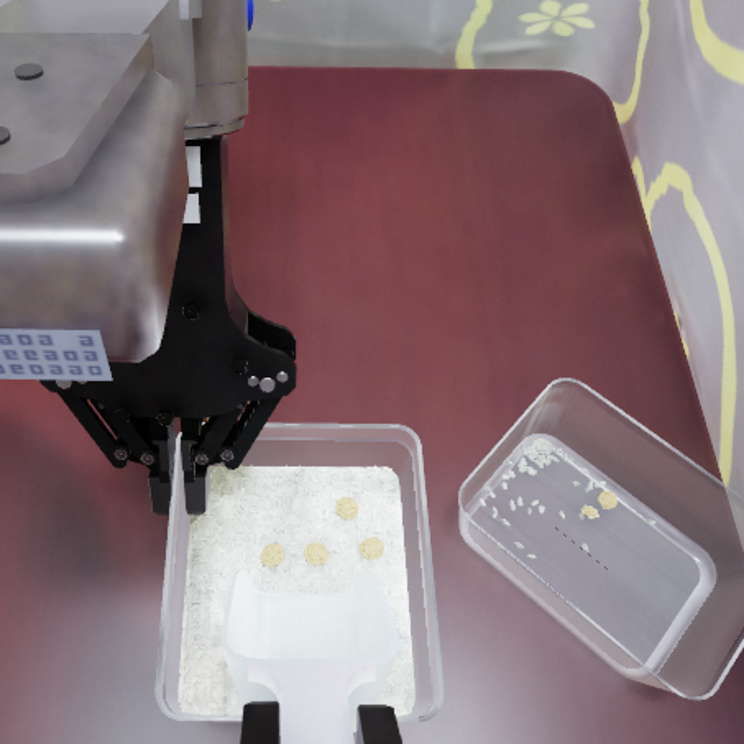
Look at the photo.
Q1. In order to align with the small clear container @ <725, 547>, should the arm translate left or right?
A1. right

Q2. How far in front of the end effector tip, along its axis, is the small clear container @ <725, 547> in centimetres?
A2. 19.9cm

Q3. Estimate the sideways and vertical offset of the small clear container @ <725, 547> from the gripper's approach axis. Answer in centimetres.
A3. 22.8cm right, 5.5cm down

